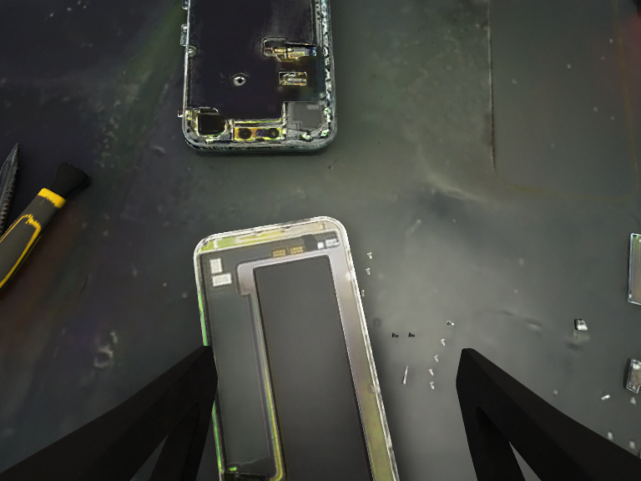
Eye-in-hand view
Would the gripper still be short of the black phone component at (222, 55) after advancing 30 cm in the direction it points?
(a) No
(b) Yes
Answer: a
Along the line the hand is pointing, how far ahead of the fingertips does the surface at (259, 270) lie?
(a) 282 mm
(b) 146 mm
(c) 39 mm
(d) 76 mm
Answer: d
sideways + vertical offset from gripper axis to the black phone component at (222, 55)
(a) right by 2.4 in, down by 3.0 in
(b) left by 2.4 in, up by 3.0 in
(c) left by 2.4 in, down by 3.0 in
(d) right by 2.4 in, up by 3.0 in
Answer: b
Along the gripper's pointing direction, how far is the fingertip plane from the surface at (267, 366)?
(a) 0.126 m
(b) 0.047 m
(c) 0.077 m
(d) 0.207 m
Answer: b
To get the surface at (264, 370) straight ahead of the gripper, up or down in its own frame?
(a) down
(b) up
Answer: a
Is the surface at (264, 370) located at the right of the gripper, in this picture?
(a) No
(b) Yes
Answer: a
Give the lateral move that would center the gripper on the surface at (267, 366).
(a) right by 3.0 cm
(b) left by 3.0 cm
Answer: b
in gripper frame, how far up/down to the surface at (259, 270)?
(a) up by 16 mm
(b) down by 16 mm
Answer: b
